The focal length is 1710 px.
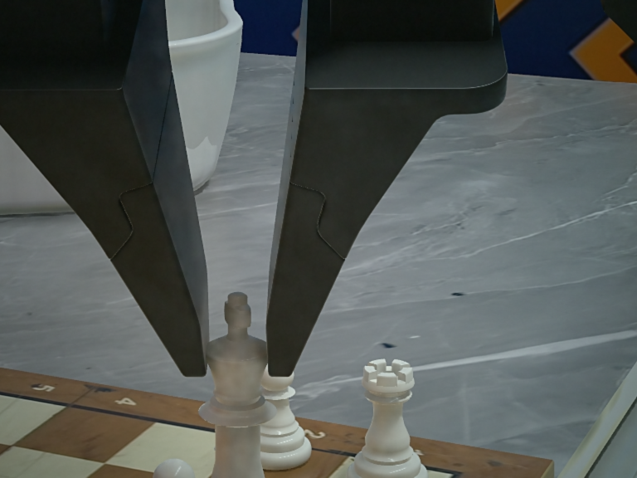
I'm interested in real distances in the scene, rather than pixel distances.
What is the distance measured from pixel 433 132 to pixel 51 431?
0.374m

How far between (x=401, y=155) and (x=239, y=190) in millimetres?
421

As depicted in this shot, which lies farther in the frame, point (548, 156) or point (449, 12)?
point (548, 156)

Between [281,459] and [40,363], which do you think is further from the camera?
[40,363]

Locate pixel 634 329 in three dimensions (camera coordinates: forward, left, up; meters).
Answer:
(0.521, -0.096, -0.027)

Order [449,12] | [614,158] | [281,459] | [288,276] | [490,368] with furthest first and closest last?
[614,158] → [490,368] → [281,459] → [288,276] → [449,12]

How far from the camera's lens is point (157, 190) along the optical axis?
10.21 inches

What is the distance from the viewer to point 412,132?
0.808ft

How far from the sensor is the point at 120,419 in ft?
1.382

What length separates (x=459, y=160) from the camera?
711mm

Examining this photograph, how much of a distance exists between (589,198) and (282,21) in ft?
1.240

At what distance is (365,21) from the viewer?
25.1cm

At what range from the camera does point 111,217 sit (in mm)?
262

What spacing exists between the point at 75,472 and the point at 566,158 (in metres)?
0.370

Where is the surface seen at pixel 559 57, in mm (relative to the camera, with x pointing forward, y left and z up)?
(933, -131, 99)

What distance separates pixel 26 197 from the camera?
2.069 feet

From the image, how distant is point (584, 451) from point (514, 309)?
0.098m

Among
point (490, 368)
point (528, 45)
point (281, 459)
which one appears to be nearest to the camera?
point (281, 459)

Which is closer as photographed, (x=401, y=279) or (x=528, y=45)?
(x=401, y=279)

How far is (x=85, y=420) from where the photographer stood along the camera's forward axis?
42.1 cm

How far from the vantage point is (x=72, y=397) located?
435 millimetres

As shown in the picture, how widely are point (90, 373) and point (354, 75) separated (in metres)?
0.262

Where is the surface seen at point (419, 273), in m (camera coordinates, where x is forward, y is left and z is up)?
(0.572, -0.034, -0.011)
